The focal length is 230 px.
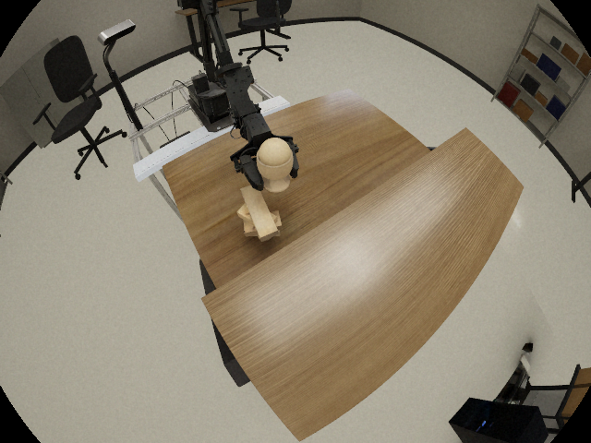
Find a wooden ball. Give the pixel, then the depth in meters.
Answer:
(269, 154), 0.274 meters

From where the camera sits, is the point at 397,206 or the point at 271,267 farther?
the point at 397,206

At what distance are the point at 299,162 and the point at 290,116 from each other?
0.587 feet

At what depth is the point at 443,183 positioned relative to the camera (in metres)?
0.332

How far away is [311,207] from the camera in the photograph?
460 millimetres

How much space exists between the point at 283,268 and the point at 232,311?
7.8 centimetres

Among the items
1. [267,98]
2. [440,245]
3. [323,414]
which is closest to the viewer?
[323,414]

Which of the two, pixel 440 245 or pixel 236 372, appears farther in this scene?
pixel 440 245

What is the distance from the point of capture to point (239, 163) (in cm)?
32.4

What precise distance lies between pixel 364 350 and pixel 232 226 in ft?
1.053

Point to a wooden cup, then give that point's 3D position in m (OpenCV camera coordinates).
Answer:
(271, 177), at (-0.031, -0.057, 0.299)

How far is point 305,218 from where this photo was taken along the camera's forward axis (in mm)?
448

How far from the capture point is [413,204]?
0.309 metres

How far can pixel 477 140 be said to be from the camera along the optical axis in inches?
15.75

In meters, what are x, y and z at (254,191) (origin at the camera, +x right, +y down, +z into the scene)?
(-0.066, -0.048, 0.368)

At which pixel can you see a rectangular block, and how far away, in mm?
[254, 202], 358 mm

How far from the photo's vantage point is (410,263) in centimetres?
26.7

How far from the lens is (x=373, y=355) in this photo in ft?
0.709

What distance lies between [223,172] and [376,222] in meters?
0.359

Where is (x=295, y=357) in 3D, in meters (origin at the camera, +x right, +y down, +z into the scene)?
(0.000, 0.144, 0.217)
